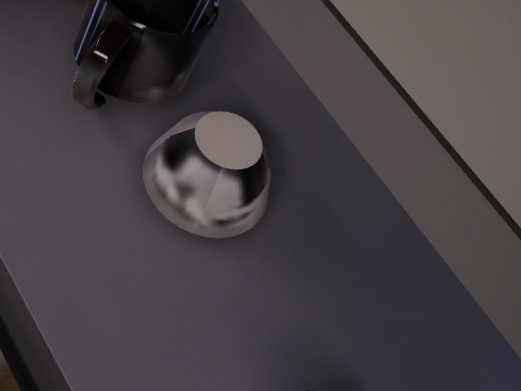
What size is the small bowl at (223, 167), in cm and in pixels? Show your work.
Actual size ≈ 8.1 cm
Edges: (143, 175), (270, 175)
Size in pixels = 270 - 143 = 127 px
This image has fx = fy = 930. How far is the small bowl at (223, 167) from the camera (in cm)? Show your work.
Depth = focal length * actual size / size in pixels = 930 * 8.1 / 127 = 59.3 cm
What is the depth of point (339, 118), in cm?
29.1
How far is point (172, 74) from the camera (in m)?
0.605
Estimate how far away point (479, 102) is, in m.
0.277
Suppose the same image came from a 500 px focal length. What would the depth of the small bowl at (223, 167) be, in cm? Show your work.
Depth = focal length * actual size / size in pixels = 500 * 8.1 / 127 = 31.9 cm
